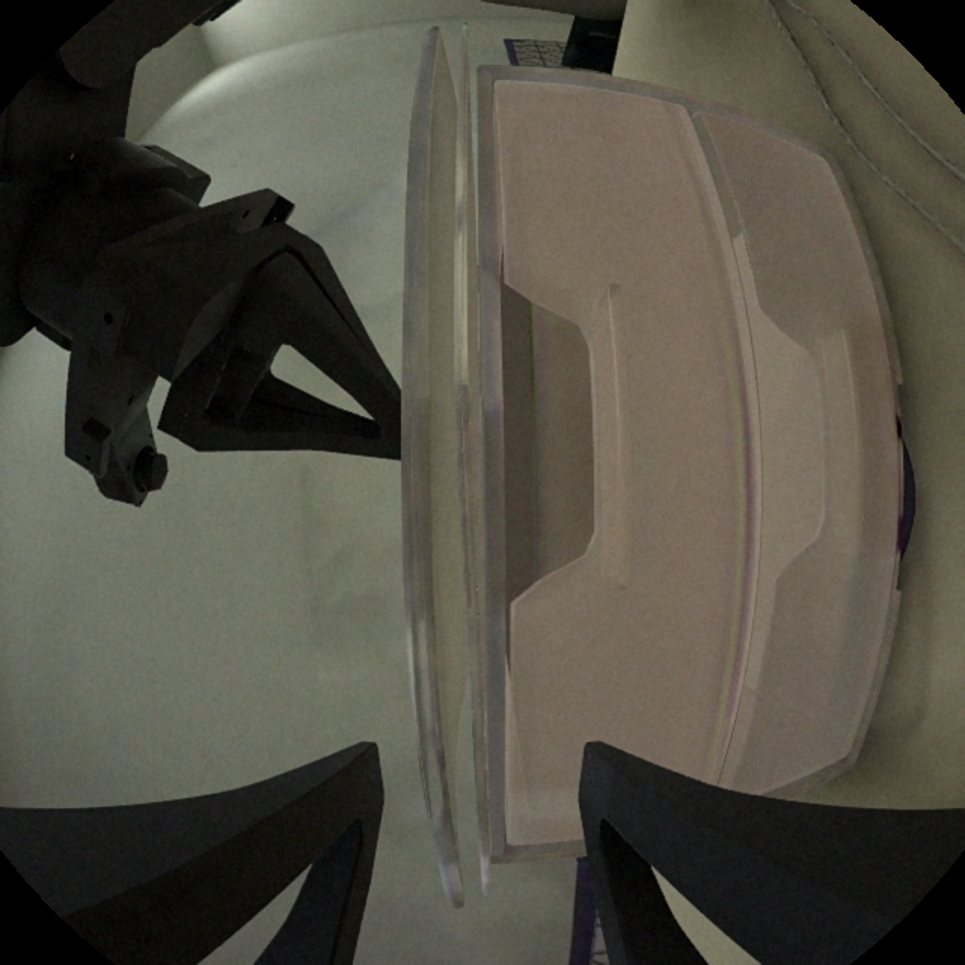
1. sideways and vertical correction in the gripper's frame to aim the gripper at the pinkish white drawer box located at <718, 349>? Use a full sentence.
It's 5.3 cm right and 8.1 cm up in the gripper's frame.
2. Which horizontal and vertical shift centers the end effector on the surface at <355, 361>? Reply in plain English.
3.6 cm left and 8.6 cm up to line up with the surface at <355, 361>.
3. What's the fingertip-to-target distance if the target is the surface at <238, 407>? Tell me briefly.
The surface at <238, 407> is 11.9 cm away.
